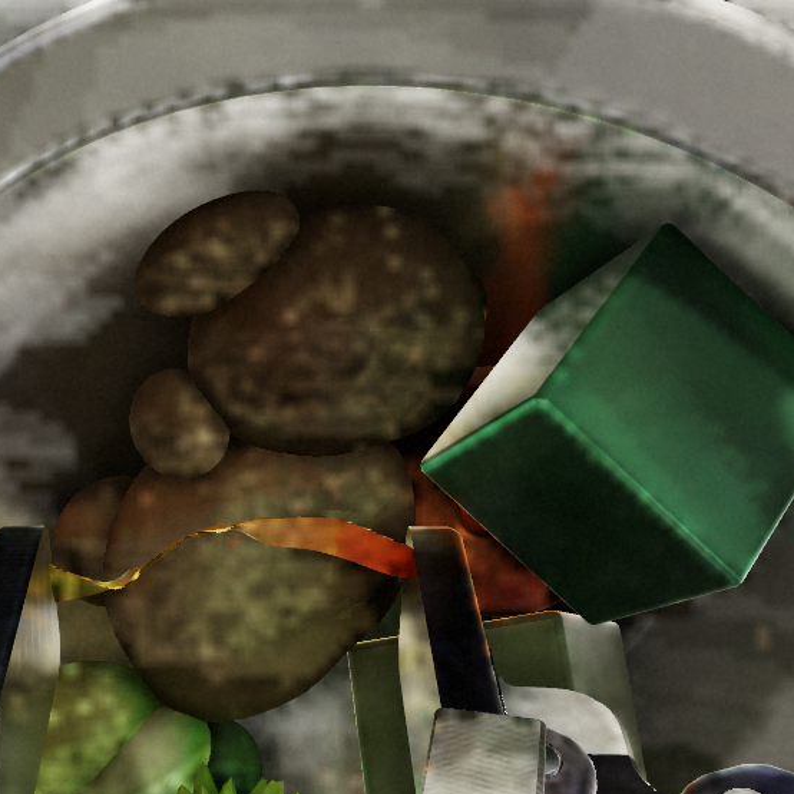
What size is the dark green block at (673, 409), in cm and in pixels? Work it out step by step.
Physical span ≈ 4.0 cm
Opposite edges: (527, 568), (765, 310)
Span in pixels = √((765 − 527)² + (568 − 310)²) = 351 px
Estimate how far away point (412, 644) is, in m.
0.166
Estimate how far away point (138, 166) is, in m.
0.156
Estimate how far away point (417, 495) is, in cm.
18.8
